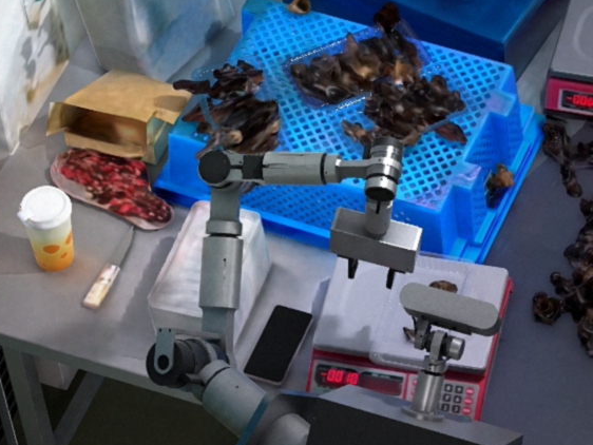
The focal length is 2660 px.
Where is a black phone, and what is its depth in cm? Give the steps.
Position in the image: (276, 360)
Opposite edges: (260, 335), (296, 353)
Apparent size = sqrt((296 - 260)**2 + (353 - 335)**2) = 40 px
Physical size ~ 7.4 cm
Distance = focal length * physical size / apparent size = 2660 * 7.4 / 40 = 492.1 cm
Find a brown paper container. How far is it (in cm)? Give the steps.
Position in the image: (138, 114)
Opposite edges: (108, 153), (127, 70)
Apparent size = sqrt((127 - 108)**2 + (153 - 70)**2) = 85 px
Physical size ~ 15.8 cm
Distance = focal length * physical size / apparent size = 2660 * 15.8 / 85 = 494.4 cm
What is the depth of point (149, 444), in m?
5.457
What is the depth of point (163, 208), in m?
4.827
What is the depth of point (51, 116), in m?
4.892
